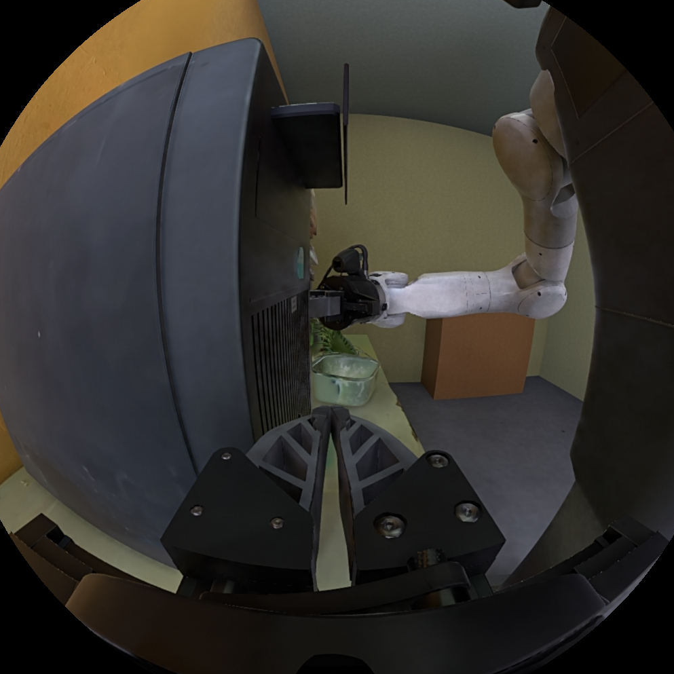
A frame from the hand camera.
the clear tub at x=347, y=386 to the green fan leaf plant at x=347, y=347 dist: 26 centimeters
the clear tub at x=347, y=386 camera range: 51 centimeters
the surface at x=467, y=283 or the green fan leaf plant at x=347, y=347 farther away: the green fan leaf plant at x=347, y=347
